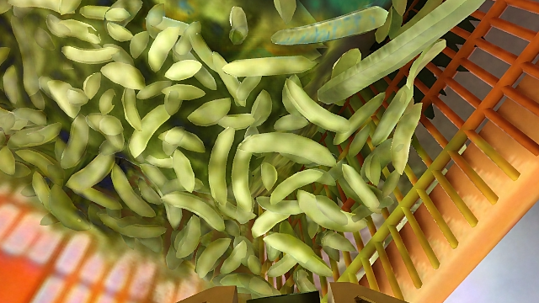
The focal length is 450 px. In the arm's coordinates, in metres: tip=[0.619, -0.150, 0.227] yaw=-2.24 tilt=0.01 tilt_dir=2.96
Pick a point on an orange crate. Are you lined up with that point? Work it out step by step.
Orange crate: at (419, 277)
Where the gripper would land: (273, 41)
Gap right in the picture ≈ 0.070 m
Gap up in the picture ≈ -0.101 m
Picture right, in the arm's axes = (cos(yaw), sin(yaw)) = (cos(-2.24), sin(-2.24)) = (-0.620, -0.784)
Picture up, in the arm's axes = (-sin(yaw), cos(yaw)) = (0.784, -0.620)
Move = gap right × picture right + gap up × picture up = 0.070 × (-0.620, -0.784) + (-0.101) × (0.784, -0.620) = (-0.123, 0.008) m
Target = tip + move = (0.619, -0.150) + (-0.123, 0.008) = (0.496, -0.142) m
Length of the move = √((-0.123)² + 0.008²) = 0.123 m
Lined up (within 0.02 m)? 0.123 ≥ 0.02, so no
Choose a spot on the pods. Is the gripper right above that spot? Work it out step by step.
Pods: at (100, 34)
Where the gripper would land: (273, 41)
Gap right in the picture ≈ -0.112 m
Gap up in the picture ≈ -0.003 m
Picture right, in the arm's axes = (cos(yaw), sin(yaw)) = (cos(-2.24), sin(-2.24)) = (-0.620, -0.784)
Picture up, in the arm's axes = (-sin(yaw), cos(yaw)) = (0.784, -0.620)
Move = gap right × picture right + gap up × picture up = -0.112 × (-0.620, -0.784) + (-0.003) × (0.784, -0.620) = (0.067, 0.090) m
Target = tip + move = (0.619, -0.150) + (0.067, 0.090) = (0.686, -0.060) m
Length of the move = √(0.067² + 0.090²) = 0.112 m
Lined up (within 0.02 m)? 0.112 ≥ 0.02, so no
